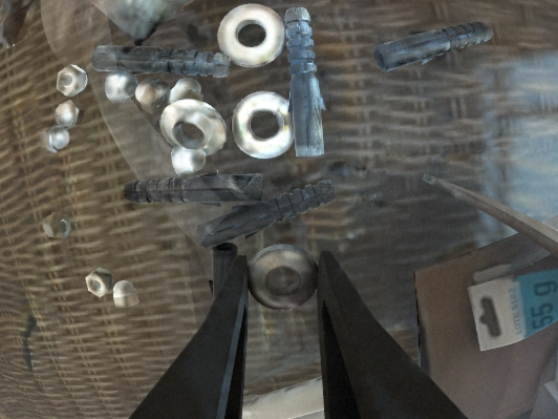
Would you say the wall plug at (301, 82) is less than 3 cm from the gripper's fingertips?
(A) Yes (B) No
B

